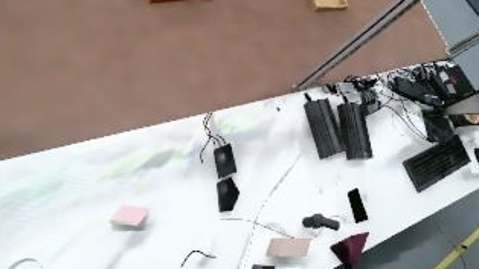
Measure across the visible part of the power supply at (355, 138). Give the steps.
Actual size ≈ 26.2 cm
Edges: (349, 102), (360, 160)
Apparent size = sqrt((360 - 349)^2 + (160 - 102)^2) = 59 px
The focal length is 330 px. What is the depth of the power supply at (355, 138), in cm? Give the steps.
Depth = focal length * actual size / apparent size = 330 * 26.2 / 59 = 146.5 cm
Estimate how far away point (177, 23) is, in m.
1.406
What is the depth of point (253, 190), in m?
1.238
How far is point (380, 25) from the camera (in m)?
1.081
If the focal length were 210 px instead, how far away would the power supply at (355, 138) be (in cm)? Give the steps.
Depth = focal length * actual size / apparent size = 210 * 26.2 / 59 = 93.3 cm
